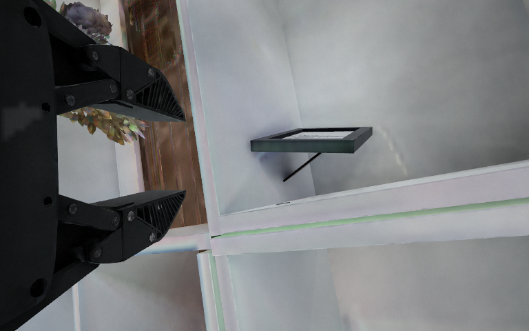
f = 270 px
(1) What direction, left or right, puts the gripper in line with the spot at (x=292, y=141)?
Solution: Right.
(2) how to center the jaws on the spot at (x=253, y=143)? left or right, up or down, how much
Solution: Right 1.6 inches; up 0.8 inches.
(3) Along the approach vector, what's the offset from the TCP to the spot at (x=292, y=141)?
Solution: 3.9 inches.
(4) Is the gripper going to be short of the spot at (x=177, y=238) even after moving 6 inches in the direction it points?
Solution: No.
